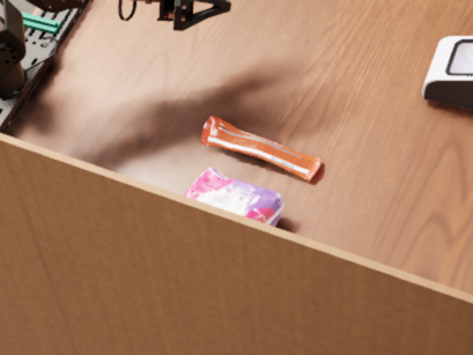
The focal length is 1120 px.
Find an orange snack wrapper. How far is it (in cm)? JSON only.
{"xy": [265, 147], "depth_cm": 164.3}
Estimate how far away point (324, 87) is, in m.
1.722
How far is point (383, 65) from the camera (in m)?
1.734
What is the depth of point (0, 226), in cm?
79.4
